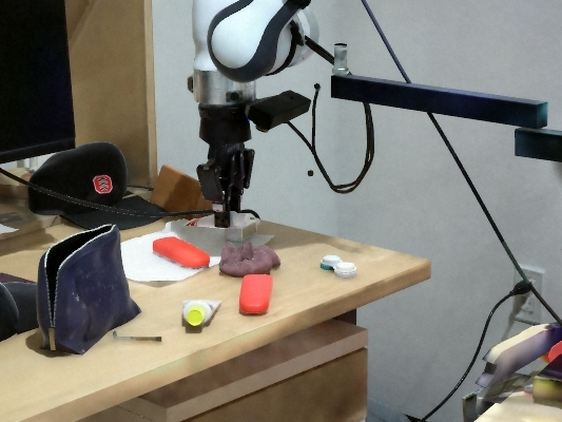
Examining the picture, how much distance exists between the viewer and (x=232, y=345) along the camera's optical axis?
176.7cm

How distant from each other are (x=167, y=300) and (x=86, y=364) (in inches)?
9.48

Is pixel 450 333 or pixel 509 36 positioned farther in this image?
pixel 450 333

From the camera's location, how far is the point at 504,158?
285.8 cm

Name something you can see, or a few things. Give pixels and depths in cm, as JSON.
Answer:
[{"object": "purple scrunchie", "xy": [258, 260], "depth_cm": 199.2}, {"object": "red case", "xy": [252, 292], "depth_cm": 186.4}, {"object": "white tube", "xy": [186, 305], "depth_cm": 179.8}, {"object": "navy blue pouch", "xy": [89, 290], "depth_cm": 172.4}]

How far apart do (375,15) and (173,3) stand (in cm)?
49.9

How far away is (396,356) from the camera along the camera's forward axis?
3156mm

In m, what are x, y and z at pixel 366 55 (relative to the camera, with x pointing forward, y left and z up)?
(3.038, -0.181, 0.329)

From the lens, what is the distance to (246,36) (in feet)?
6.03

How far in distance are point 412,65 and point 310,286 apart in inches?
43.78

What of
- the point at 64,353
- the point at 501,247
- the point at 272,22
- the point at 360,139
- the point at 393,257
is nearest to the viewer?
the point at 64,353

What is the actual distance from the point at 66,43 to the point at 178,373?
552mm

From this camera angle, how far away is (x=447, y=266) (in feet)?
9.88

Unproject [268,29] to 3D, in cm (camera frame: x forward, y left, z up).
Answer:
(183.2, 1.6, 23.2)

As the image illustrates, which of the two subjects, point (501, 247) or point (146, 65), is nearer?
point (146, 65)

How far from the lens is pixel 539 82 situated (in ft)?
9.08

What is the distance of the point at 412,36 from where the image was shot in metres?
2.95

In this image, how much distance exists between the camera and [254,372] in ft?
6.34
